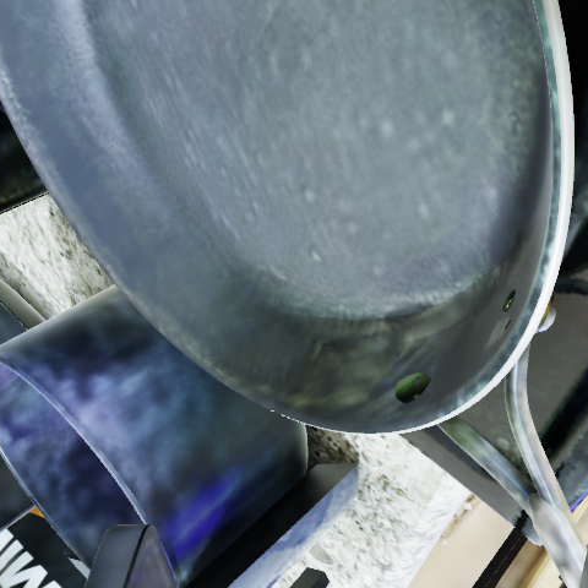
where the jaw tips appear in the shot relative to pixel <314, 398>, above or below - Below.
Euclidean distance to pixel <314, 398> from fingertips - 7.4 inches.
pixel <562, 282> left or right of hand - Right.
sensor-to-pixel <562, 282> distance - 10.2 inches.
